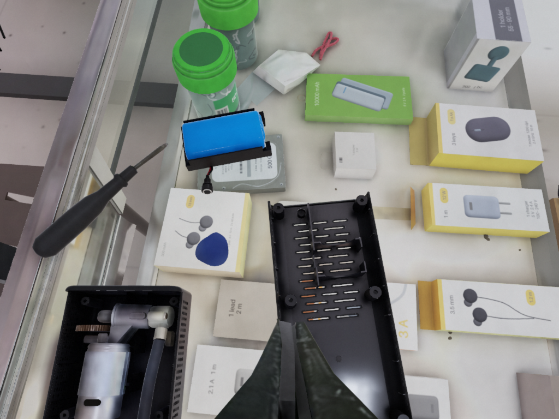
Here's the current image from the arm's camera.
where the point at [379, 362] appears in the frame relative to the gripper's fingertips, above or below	below
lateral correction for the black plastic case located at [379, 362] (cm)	7.1 to the right
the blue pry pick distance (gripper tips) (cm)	19.4
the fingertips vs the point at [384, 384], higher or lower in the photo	higher
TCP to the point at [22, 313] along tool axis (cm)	9.7
